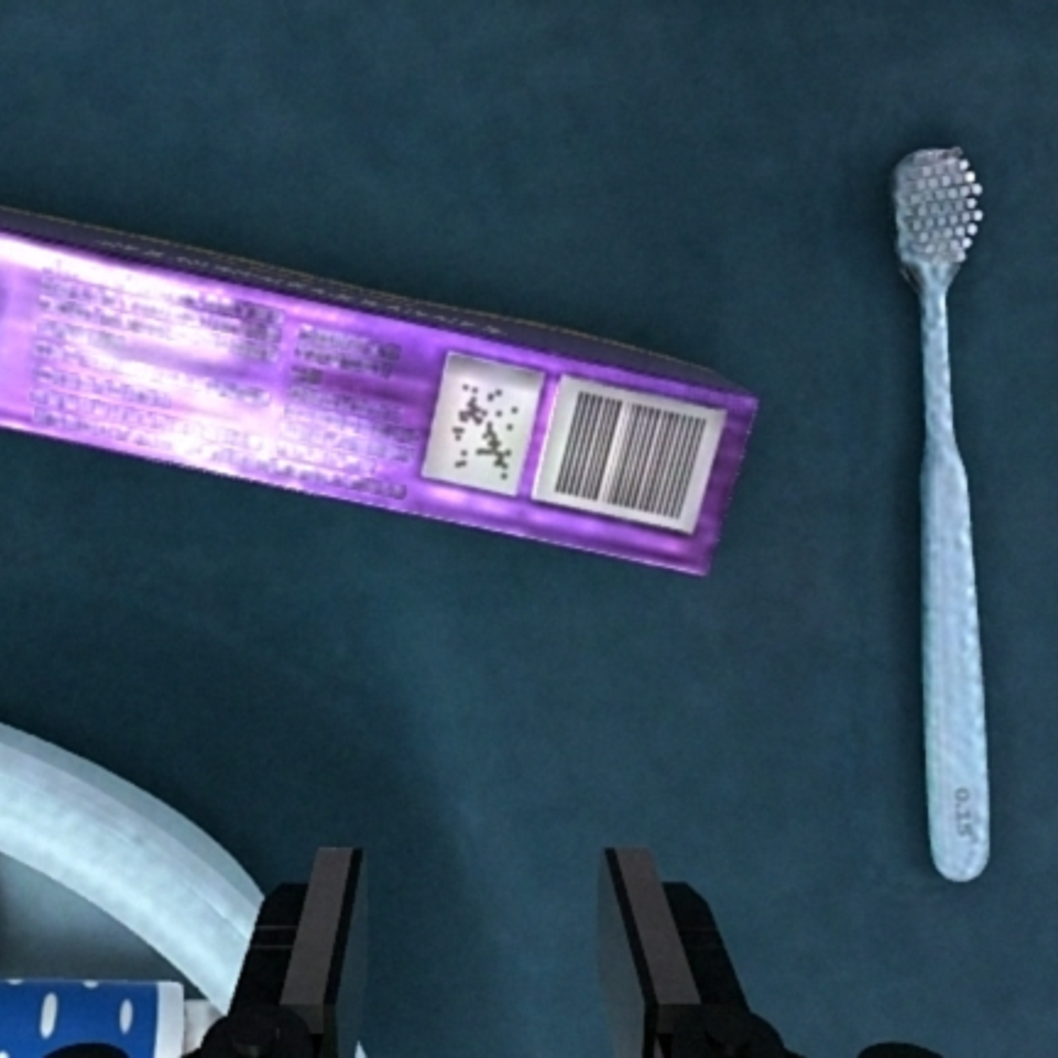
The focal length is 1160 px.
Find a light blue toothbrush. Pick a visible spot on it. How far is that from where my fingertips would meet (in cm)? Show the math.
Where the fingertips would meet: at (483, 925), depth ≈ 16.8 cm
Light blue toothbrush: at (922, 219), depth ≈ 25.5 cm
Forward = object depth - fingertip depth = 25.5 - 16.8 = 8.7 cm
Right of the fingertips ≈ 9.9 cm
Down from the fingertips ≈ -12.6 cm
Straight-line distance = sqrt(forward^2 + right^2 + down^2) = sqrt(8.7^2 + 9.9^2 + (-12.6)^2) = 18.2 cm
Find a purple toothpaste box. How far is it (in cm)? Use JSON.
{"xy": [172, 358], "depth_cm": 22.4}
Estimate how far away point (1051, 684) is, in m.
0.296
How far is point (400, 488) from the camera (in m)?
0.232
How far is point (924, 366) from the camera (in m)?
0.272
